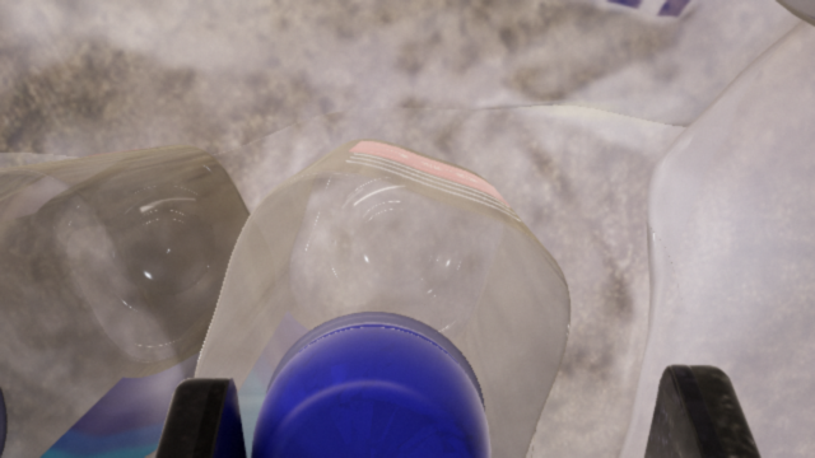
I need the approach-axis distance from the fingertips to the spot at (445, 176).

Around 10 centimeters.

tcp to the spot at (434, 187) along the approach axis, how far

Around 7 centimeters.

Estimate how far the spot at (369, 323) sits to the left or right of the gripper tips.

1 centimeter left.

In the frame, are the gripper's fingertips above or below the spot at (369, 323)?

The gripper's fingertips appear below the spot at (369, 323) in the frame.

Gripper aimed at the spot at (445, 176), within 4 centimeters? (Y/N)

Y.

